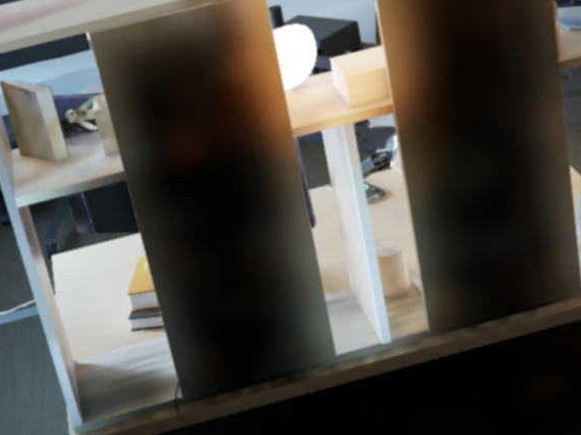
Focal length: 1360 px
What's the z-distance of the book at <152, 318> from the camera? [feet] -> Approximately 9.2 ft.
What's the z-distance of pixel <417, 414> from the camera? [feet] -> Approximately 8.7 ft.
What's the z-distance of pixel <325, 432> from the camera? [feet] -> Approximately 8.7 ft.
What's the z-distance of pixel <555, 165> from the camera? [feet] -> Approximately 8.2 ft.
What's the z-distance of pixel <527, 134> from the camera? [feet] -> Approximately 8.0 ft.
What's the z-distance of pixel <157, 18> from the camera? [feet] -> Approximately 7.3 ft.
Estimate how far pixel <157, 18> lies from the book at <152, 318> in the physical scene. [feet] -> roughly 2.6 ft
